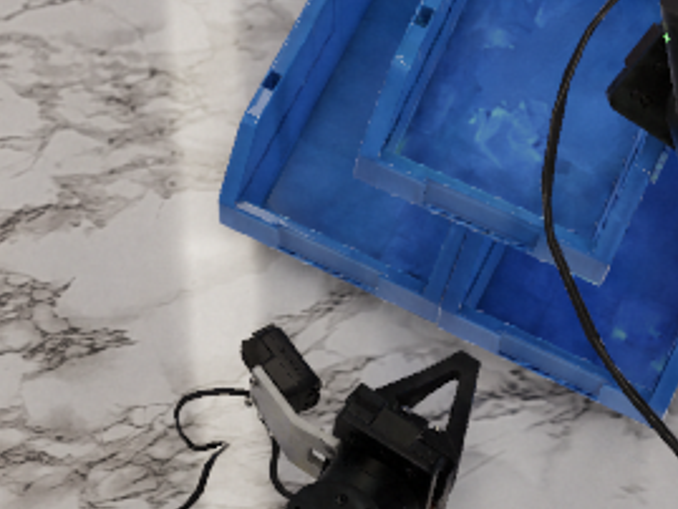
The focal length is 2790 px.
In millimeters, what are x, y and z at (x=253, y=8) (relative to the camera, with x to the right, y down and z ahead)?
(-56, -162, 1839)

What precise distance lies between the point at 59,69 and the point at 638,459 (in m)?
0.453

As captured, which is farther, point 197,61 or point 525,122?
point 197,61

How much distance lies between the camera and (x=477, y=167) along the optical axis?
1.589 metres

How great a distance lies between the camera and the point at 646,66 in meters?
1.419

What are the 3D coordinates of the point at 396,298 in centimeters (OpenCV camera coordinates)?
(3.6, 2.7, 172.8)

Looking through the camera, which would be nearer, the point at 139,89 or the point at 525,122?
the point at 525,122

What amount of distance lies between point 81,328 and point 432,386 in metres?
0.261

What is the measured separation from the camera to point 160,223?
5.843 ft

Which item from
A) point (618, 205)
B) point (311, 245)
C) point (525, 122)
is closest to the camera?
point (618, 205)

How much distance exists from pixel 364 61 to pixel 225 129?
10.2 cm

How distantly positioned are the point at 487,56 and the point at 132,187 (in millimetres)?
289

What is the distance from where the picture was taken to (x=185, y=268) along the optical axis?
1770 mm

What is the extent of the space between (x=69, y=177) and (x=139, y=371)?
0.459ft

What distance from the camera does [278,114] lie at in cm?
172.7

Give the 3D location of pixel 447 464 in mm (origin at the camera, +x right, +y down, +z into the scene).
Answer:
(61, 118, 1561)

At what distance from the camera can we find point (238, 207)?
67.80 inches

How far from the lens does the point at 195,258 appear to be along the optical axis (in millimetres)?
1773

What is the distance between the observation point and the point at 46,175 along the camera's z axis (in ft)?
5.875

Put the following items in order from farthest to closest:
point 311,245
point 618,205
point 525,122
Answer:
point 311,245 → point 525,122 → point 618,205

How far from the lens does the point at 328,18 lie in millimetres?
1744

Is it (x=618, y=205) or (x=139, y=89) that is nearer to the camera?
(x=618, y=205)

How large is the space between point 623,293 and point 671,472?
4.75 inches
